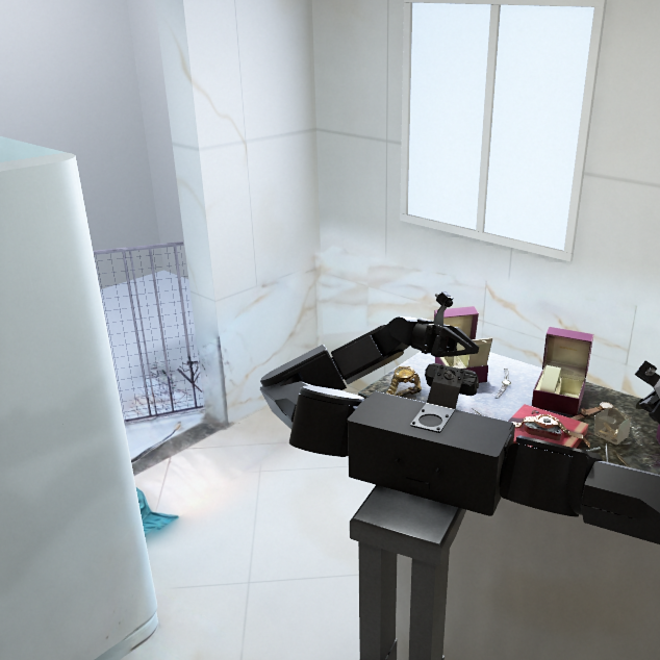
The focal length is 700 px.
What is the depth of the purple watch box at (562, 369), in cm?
172.9
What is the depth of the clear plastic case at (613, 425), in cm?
164.6
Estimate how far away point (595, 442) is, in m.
1.586
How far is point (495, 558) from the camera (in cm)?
188.2
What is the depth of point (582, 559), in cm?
171.3
